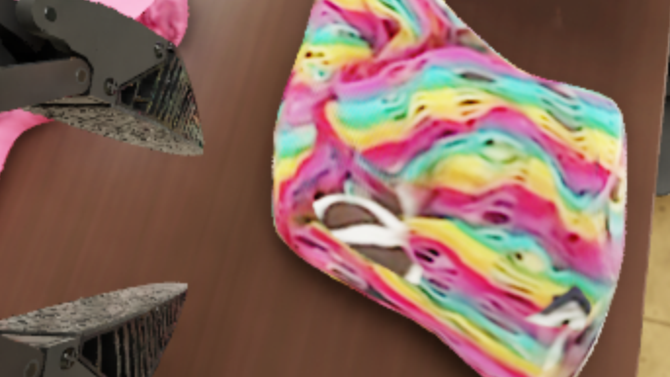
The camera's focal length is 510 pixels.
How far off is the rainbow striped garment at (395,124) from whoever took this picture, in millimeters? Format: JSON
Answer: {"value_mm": 292}
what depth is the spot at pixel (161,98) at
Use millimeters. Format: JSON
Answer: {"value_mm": 155}
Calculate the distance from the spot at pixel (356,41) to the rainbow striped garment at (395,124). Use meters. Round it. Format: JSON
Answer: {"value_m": 0.07}
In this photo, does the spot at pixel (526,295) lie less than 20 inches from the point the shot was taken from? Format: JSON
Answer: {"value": true}
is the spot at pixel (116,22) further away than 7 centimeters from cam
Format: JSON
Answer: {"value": true}
